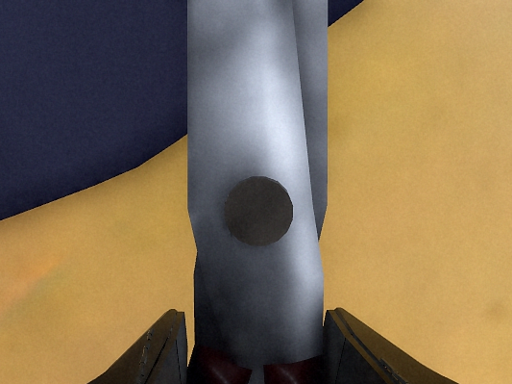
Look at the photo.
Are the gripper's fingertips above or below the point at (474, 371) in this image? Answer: Above
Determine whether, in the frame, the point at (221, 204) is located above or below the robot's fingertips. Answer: Above
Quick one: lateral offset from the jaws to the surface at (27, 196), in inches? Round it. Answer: Left by 2in
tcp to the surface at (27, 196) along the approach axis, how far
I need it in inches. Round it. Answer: 2in
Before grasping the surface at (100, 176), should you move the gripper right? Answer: Nope
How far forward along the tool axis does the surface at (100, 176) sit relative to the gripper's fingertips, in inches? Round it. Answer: 2in
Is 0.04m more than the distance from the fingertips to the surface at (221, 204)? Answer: Yep
